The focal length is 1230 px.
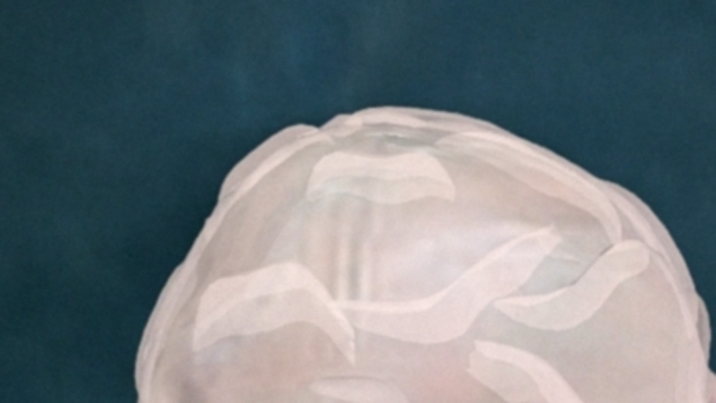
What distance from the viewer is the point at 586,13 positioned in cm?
29.9

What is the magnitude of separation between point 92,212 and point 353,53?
7.7cm

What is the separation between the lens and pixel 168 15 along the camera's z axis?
0.995 ft

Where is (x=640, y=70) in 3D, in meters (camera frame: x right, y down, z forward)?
(0.070, -0.032, 0.301)

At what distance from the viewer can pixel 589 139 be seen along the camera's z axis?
30.4 cm

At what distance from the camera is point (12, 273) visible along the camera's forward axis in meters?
0.317

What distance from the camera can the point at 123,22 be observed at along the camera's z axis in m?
0.304

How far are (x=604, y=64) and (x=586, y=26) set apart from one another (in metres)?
0.010

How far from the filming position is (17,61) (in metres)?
0.307

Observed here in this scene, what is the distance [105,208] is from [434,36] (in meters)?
0.093

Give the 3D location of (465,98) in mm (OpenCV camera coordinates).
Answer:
(27, -25, 304)

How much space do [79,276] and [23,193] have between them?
2.5 cm

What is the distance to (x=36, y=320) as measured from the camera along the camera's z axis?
319mm

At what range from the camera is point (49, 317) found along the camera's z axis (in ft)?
1.045

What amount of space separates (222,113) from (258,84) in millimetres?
12

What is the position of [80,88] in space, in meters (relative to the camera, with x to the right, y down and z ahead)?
(-0.069, -0.028, 0.307)

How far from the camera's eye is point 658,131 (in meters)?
0.303

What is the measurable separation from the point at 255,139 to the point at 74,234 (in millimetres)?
52
